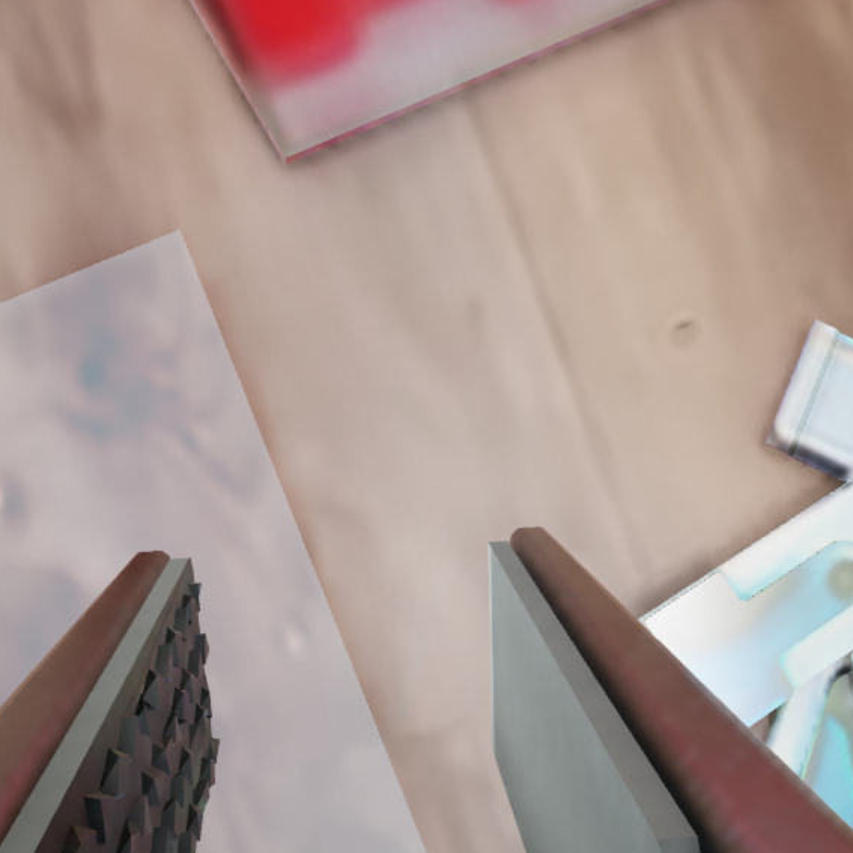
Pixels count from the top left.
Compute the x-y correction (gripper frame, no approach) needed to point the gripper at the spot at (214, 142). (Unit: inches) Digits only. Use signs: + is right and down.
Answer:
(-0.8, -2.3)
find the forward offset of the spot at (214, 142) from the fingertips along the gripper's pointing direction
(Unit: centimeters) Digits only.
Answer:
6.0
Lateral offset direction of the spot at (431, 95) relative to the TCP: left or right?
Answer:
right
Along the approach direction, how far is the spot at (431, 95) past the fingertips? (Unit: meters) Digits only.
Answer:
0.061
